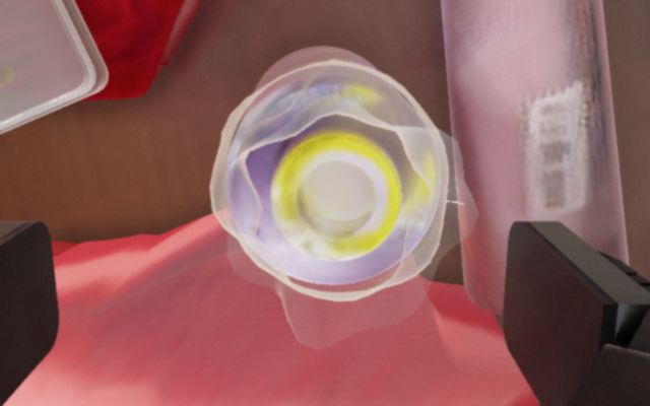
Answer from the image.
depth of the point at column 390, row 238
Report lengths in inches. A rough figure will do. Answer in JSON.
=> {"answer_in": 6}
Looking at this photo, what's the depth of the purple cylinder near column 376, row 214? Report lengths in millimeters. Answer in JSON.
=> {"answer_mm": 132}
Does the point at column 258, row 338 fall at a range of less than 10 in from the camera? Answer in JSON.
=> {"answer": true}
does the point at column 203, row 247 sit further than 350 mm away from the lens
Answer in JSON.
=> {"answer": false}
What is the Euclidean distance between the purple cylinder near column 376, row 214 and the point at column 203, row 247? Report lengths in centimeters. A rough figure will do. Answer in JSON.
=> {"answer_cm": 9}
